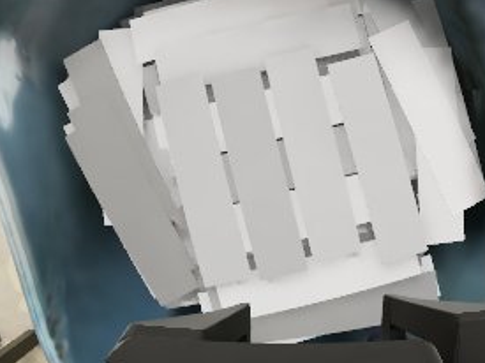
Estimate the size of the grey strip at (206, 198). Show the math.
Real size ≈ 15.0 cm
Edge pixels: (178, 81), (227, 281)
Size in the image = √((227 - 178)² + (281 - 81)²) = 206 px
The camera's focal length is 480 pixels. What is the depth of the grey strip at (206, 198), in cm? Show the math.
Depth = focal length × real size / size in the image = 480 × 15.0 / 206 = 35.0 cm
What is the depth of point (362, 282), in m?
0.346
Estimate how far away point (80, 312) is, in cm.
27.3
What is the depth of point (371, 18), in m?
0.363
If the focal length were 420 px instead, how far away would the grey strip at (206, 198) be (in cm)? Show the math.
Depth = focal length × real size / size in the image = 420 × 15.0 / 206 = 30.6 cm
